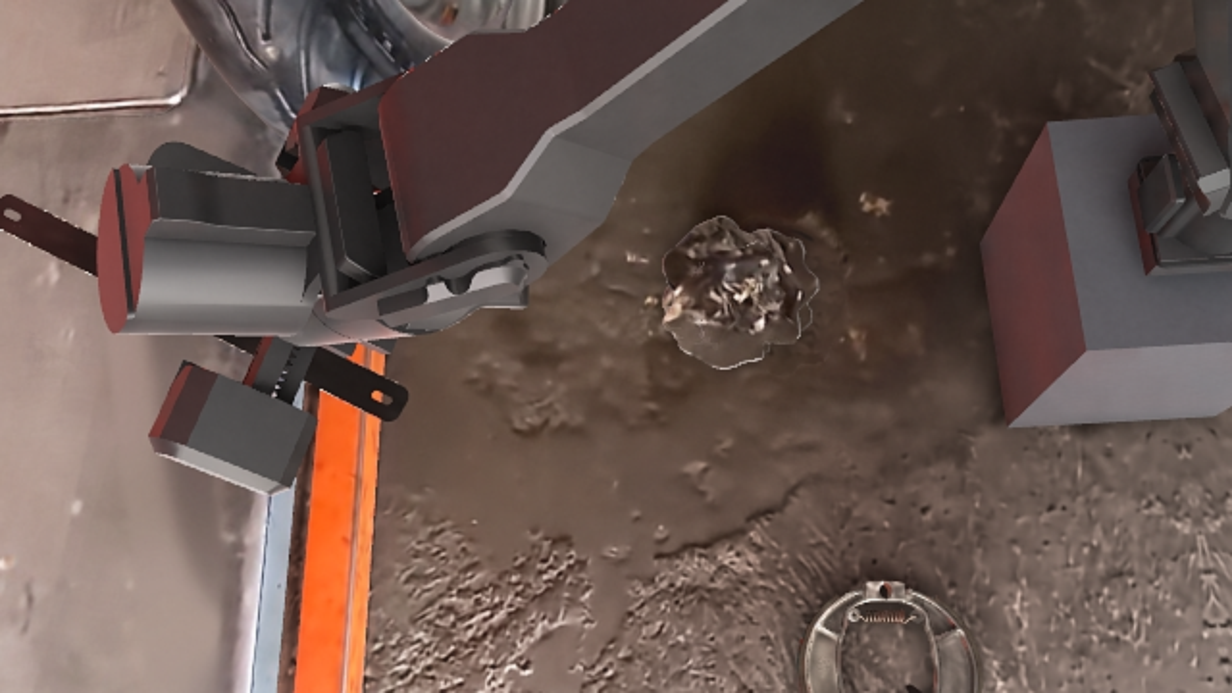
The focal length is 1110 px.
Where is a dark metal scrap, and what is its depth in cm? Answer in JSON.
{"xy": [732, 270], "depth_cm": 79.5}
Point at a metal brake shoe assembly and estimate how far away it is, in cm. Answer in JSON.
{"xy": [944, 632], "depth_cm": 73.0}
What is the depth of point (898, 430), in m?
0.79
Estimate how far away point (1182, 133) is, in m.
0.48
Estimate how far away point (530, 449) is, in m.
0.81
